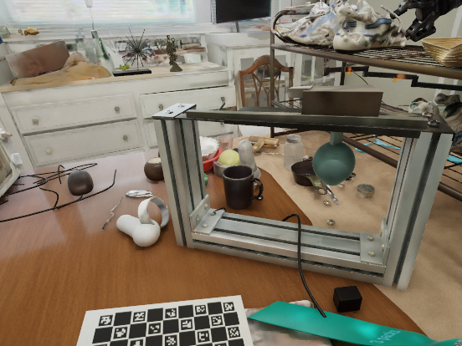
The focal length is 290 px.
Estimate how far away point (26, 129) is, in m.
1.671
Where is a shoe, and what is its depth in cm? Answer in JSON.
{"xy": [371, 24], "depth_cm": 63.5}
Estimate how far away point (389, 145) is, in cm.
97.1
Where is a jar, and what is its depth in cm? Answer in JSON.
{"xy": [291, 157], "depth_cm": 82.1}
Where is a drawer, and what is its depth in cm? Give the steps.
Position in the image: (73, 139)
Endpoints: (80, 128), (86, 157)
Apparent span = sqrt((86 - 80)**2 + (157 - 128)**2) = 30 px
Actual span ~ 18.9 cm
Depth = focal length * actual span / apparent span = 290 * 18.9 / 30 = 182.7 cm
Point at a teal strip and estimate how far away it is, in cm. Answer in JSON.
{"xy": [313, 325], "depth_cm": 39.3}
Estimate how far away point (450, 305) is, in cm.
44.9
